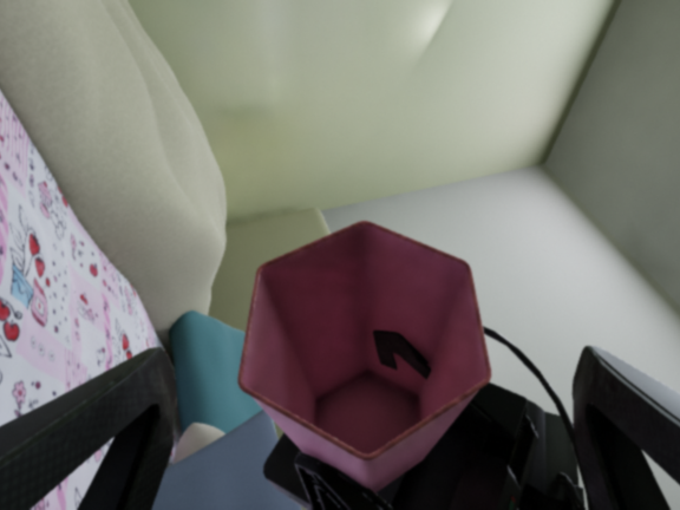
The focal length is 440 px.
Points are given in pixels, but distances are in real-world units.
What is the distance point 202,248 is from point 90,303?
0.385m

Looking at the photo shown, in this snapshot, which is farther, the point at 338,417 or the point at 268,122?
the point at 268,122

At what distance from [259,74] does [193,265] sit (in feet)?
2.819

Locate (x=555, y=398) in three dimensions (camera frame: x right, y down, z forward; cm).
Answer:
(12.4, 8.3, 24.3)

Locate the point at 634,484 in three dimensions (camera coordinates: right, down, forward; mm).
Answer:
(56, 44, 78)

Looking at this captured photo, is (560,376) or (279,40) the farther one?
(560,376)

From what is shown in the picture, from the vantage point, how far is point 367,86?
1861 mm

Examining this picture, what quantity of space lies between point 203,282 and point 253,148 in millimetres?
802

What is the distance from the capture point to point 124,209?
90.7 centimetres

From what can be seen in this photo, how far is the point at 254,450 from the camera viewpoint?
916 millimetres

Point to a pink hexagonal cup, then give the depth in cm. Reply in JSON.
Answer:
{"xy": [295, 346], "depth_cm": 17.0}

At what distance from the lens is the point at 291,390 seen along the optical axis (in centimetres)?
16.2

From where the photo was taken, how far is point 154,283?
114.3cm

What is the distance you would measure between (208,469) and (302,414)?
0.729 meters

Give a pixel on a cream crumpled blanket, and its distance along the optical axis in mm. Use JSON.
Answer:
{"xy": [146, 214], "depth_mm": 947}

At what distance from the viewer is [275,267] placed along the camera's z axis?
137 mm

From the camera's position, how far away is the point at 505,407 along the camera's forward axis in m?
0.194

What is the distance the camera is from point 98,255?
3.009ft

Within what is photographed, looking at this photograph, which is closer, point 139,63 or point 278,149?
point 139,63
